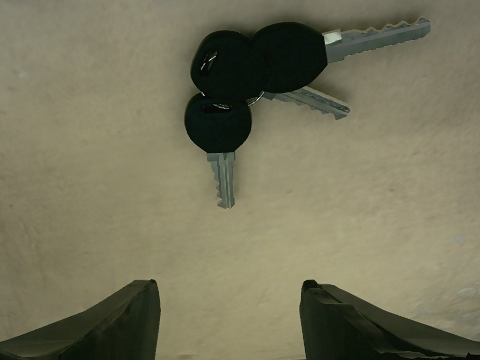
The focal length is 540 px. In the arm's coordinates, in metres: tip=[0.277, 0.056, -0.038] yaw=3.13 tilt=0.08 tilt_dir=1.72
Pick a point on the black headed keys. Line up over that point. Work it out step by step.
Black headed keys: pixel (228, 86)
Spot straight below the gripper: (226, 127)
Offset right in the picture: about 0.001 m
Offset up in the picture: about 0.016 m
Picture right, in the arm's axes = (cos(yaw), sin(yaw)) = (cos(3.13), sin(3.13)) = (-1.000, 0.012)
Picture up, in the arm's axes = (-sin(yaw), cos(yaw)) = (-0.012, -1.000)
Move = offset right * picture right + offset up * picture up = 0.001 * (-1.000, 0.012) + 0.016 * (-0.012, -1.000) = (-0.001, -0.016) m
New position = tip + move = (0.277, 0.056) + (-0.001, -0.016) = (0.276, 0.040) m
Distance to move = sqrt((-0.001)^2 + (-0.016)^2) = 0.016 m
Lined up before the move (within 0.02 m)? 0.016 < 0.02, so yes
